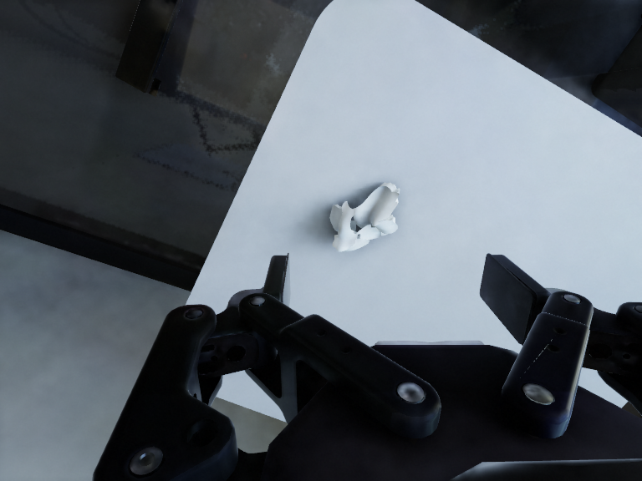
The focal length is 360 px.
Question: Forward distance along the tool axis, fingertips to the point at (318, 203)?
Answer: Along the tool axis, the point at (318, 203) sits beyond the tool tip by 4.2 in.

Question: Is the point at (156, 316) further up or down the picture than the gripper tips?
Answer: The point at (156, 316) is further down in the picture.

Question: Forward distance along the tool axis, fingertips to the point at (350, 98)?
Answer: Along the tool axis, the point at (350, 98) sits beyond the tool tip by 4.2 in.

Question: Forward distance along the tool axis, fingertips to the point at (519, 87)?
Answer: Along the tool axis, the point at (519, 87) sits beyond the tool tip by 4.2 in.

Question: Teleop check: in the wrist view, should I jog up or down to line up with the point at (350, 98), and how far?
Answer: To bring the jaws onto the point at (350, 98) vertically in the wrist view, the gripper should travel 2.9 in up.

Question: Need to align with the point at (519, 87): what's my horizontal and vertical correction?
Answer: Before approaching the point at (519, 87), the arm must first move 4.2 in right and 3.2 in up.

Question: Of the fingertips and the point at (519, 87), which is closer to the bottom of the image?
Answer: The fingertips are closer to the bottom edge than the point at (519, 87).

